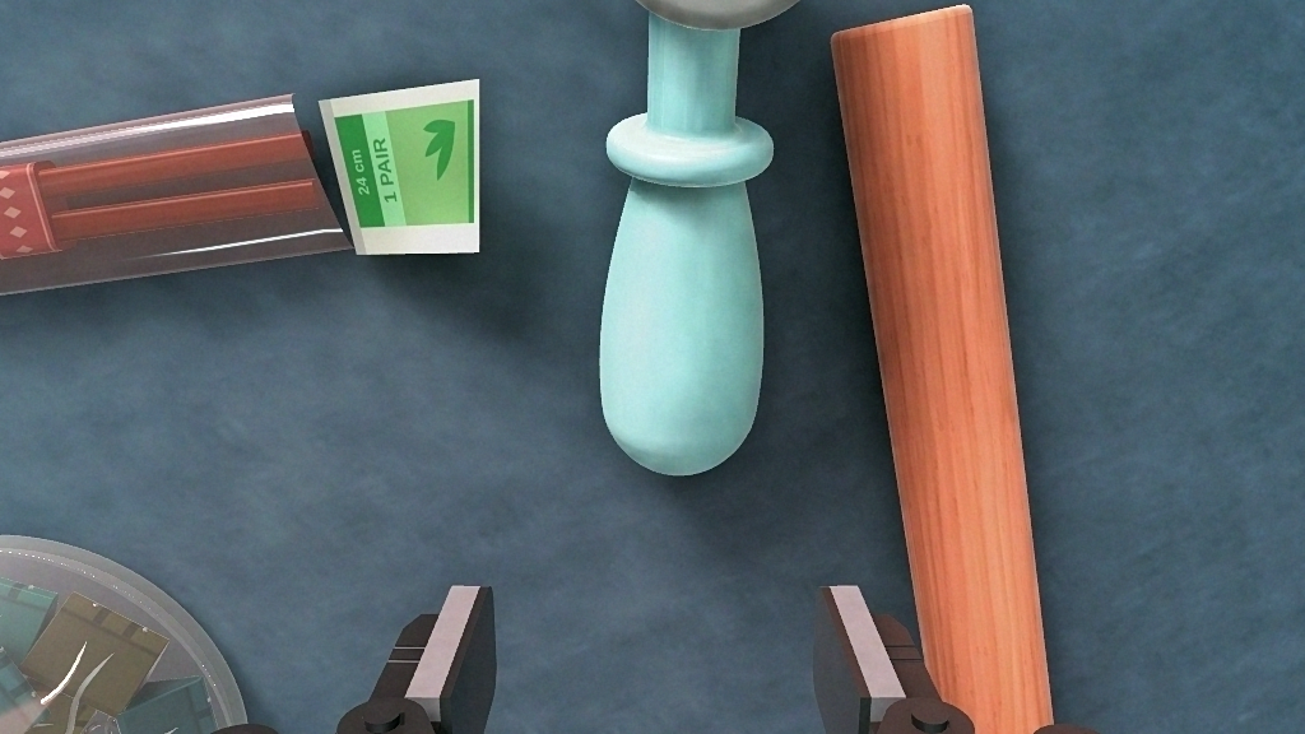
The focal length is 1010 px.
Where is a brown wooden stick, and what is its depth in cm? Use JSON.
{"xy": [941, 266], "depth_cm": 18.4}
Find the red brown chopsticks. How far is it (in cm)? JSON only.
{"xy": [210, 194], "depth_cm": 19.3}
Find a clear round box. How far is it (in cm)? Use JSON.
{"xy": [121, 582], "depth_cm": 21.7}
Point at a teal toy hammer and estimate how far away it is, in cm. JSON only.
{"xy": [700, 250], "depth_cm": 17.2}
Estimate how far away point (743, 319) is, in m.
0.18
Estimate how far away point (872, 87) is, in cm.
17.9
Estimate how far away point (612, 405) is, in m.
0.19
